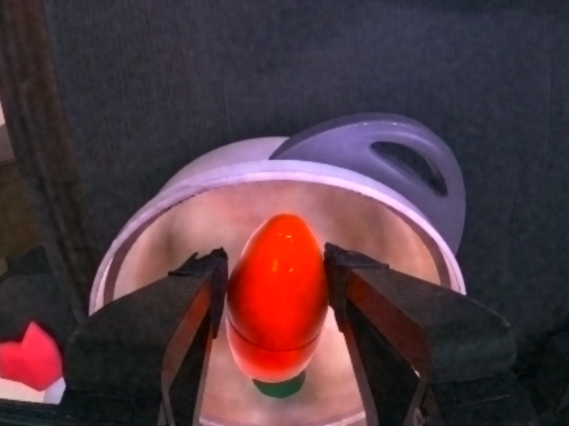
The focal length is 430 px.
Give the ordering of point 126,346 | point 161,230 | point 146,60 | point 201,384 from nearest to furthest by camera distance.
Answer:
point 126,346 → point 201,384 → point 146,60 → point 161,230

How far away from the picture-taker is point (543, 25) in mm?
136

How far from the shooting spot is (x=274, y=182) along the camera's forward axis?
0.522ft

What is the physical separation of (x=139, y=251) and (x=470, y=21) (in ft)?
0.483

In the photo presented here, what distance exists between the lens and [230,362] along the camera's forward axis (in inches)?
7.16

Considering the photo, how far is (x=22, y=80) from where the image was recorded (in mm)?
140

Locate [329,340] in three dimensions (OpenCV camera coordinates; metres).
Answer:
(0.021, 0.057, 0.188)

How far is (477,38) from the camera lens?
0.457 feet

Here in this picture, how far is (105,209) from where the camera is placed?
16.5 centimetres

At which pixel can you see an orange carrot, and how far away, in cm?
(278, 365), 13.9 cm

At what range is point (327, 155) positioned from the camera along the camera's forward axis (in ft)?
0.355

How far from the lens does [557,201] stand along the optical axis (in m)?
0.170

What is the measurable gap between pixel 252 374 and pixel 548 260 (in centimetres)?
15.1

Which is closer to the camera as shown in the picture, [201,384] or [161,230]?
[201,384]

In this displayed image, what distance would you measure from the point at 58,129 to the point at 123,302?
0.094m

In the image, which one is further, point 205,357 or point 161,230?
point 161,230

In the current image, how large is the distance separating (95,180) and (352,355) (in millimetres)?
116

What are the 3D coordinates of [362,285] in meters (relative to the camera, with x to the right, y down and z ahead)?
(0.021, 0.019, 0.110)
